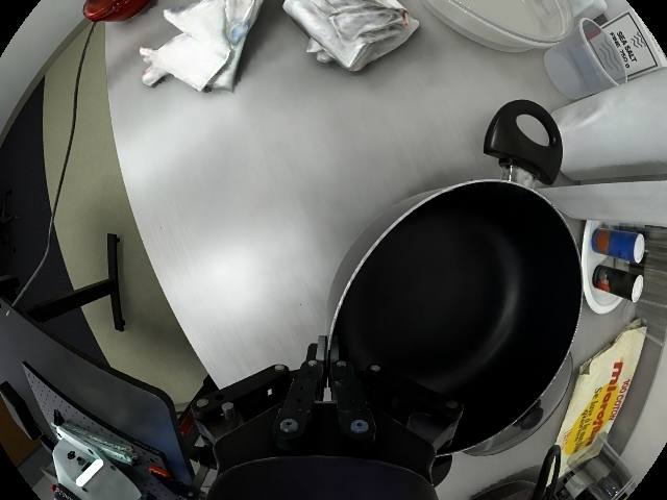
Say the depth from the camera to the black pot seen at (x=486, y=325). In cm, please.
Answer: 28.0 centimeters
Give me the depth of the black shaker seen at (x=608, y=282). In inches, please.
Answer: 9.8 inches
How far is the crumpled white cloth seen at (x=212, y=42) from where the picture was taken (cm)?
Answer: 21.7 centimeters
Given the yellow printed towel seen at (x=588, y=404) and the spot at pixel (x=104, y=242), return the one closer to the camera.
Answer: the yellow printed towel seen at (x=588, y=404)
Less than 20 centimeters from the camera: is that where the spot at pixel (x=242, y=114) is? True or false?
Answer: false
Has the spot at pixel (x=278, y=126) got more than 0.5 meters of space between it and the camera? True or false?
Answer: false
